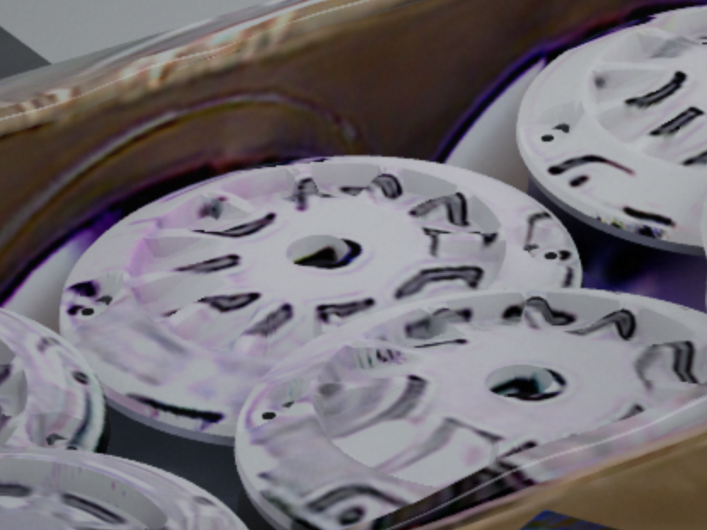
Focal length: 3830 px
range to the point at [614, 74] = 1086 mm
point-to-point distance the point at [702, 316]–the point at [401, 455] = 103 mm
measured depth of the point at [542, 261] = 1017 mm
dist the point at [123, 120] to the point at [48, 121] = 23 mm
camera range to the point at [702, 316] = 974 mm
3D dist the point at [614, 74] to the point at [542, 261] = 91 mm
